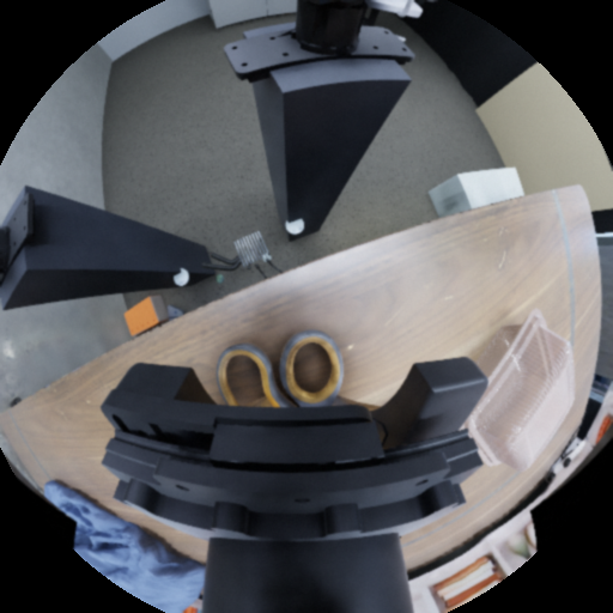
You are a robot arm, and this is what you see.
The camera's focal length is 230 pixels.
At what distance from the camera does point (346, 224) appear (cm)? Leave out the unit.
100.4
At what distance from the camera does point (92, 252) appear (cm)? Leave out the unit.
27.8
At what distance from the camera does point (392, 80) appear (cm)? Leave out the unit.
14.2
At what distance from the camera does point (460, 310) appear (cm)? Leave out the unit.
16.8
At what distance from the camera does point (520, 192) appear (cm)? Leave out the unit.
76.6
